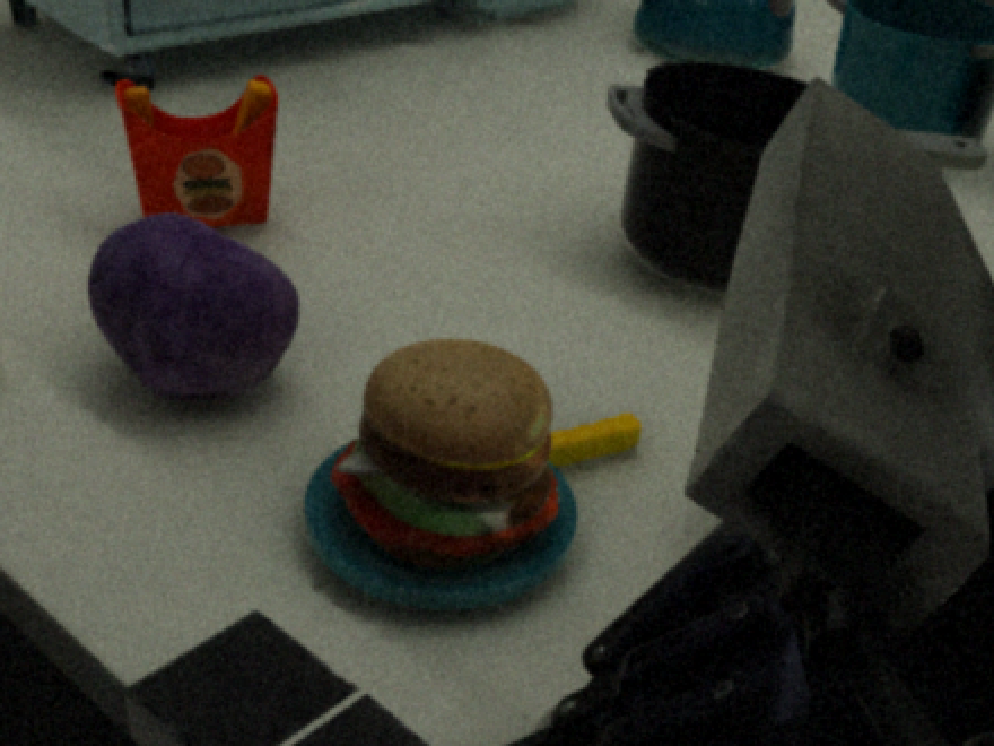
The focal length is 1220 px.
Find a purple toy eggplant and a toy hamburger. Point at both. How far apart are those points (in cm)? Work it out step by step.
Purple toy eggplant: pixel (175, 292), depth ≈ 46.7 cm
Toy hamburger: pixel (455, 401), depth ≈ 39.6 cm
Difference across the image ≈ 12.0 cm
Depth difference = 46.7 - 39.6 = 7.1 cm
Straight-line distance = √(difference across the image² + depth difference²) = √(12.0² + 7.1²) = 13.9 cm
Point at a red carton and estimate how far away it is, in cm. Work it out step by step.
Location: (181, 170)
Opposite edges: (128, 154), (272, 149)
Size in the image = √((272 - 128)² + (154 - 149)²) = 144 px
Actual size ≈ 6.8 cm
Depth = focal length · actual size / size in the image = 1220 · 6.8 / 144 = 57.6 cm
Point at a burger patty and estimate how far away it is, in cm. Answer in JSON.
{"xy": [421, 471], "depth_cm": 40.1}
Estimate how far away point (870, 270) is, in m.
0.197
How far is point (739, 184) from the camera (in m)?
0.572
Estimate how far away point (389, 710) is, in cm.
38.0
